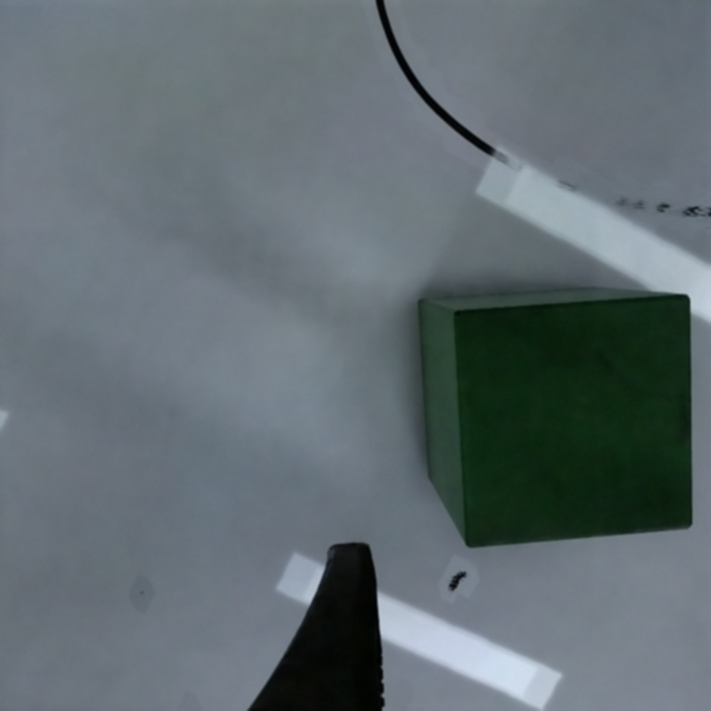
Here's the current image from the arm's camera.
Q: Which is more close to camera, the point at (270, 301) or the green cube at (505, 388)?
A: The green cube at (505, 388).
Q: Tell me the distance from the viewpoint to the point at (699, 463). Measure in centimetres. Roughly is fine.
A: Approx. 20 cm.
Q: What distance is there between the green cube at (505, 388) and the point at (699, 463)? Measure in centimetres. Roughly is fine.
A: Approx. 9 cm.
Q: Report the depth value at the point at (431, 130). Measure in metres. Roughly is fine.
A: Approx. 0.19 m.
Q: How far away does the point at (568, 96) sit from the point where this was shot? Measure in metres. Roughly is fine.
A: Approx. 0.19 m.
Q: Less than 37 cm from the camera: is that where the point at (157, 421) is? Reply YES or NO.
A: YES.
